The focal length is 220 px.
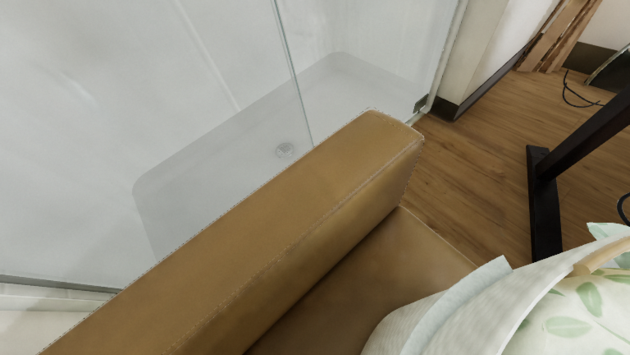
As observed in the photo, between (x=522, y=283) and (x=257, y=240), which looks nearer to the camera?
(x=522, y=283)

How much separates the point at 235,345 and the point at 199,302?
17.9cm

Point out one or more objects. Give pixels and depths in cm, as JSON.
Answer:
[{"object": "white woven laundry basket", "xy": [497, 301], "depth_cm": 13.3}, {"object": "brown slatted panel", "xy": [551, 62], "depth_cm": 125.7}]

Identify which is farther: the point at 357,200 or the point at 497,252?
the point at 497,252

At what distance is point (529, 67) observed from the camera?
1.31m

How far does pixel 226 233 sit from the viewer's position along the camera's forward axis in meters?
0.28

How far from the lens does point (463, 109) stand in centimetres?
122.3

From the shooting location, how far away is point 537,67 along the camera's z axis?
52.71 inches

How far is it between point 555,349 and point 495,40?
118.5 centimetres

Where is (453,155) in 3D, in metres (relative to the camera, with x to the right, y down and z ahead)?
(0.691, -0.109, 1.113)

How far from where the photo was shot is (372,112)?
36.1 centimetres

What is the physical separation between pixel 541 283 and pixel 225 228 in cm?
29.0

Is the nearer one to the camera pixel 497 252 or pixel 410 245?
pixel 410 245

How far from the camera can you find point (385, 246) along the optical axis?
474 millimetres

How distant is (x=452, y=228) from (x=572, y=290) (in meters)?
0.93

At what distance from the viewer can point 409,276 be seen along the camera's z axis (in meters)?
0.43

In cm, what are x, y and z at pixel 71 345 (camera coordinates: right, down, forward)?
(-26.5, 18.2, 24.2)

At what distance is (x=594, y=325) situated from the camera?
0.10m
